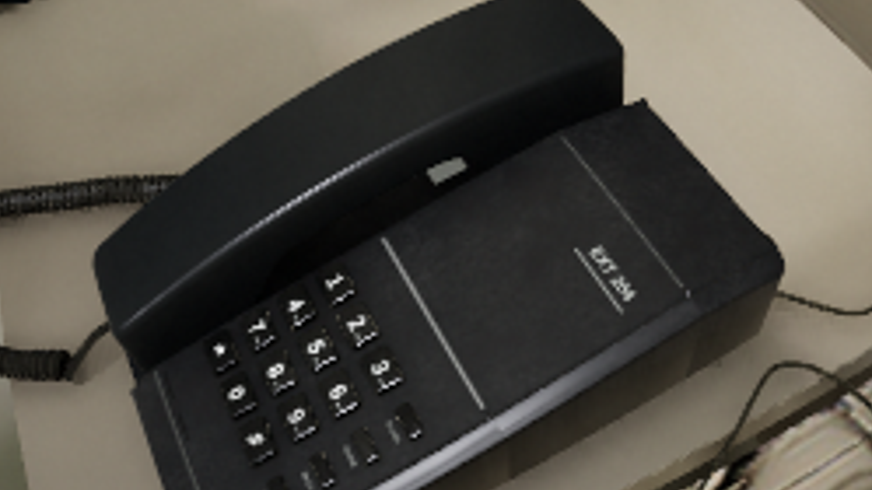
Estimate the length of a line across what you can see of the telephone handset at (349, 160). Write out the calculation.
Real size: about 18.6 cm
Opposite edges: (101, 299), (598, 21)
Apparent size = sqrt((598 - 101)^2 + (299 - 21)^2) = 569 px
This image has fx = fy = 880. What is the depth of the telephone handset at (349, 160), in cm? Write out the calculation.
Distance from the camera = focal length * real size / apparent size = 880 * 18.6 / 569 = 28.8 cm
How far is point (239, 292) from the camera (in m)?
0.275
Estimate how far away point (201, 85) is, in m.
0.390
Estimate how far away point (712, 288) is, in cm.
23.9
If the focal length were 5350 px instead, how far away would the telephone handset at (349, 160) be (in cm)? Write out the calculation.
Distance from the camera = focal length * real size / apparent size = 5350 * 18.6 / 569 = 174.9 cm
